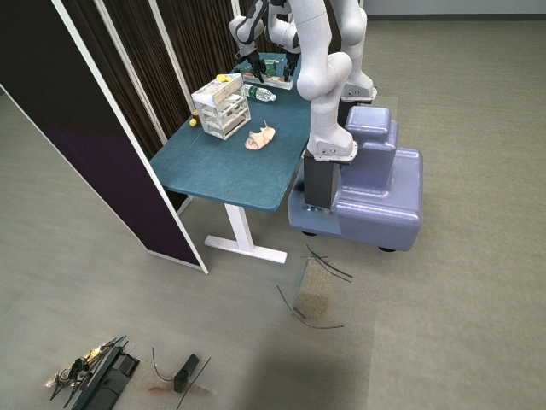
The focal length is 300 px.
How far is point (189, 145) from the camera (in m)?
1.472
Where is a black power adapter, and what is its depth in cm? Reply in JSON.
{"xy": [191, 366], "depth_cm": 144.2}
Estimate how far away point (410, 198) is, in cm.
156.1
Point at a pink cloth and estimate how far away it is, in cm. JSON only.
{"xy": [263, 138], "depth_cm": 140.4}
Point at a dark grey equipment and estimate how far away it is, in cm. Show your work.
Location: (102, 382)
Edge pixels: (94, 377), (121, 394)
Apparent size = √((121 − 94)² + (394 − 377)²) = 32 px
Real size ≈ 15.9 cm
Distance = focal length × real size ÷ apparent size = 300 × 15.9 ÷ 32 = 149.1 cm
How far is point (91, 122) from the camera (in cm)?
109.8
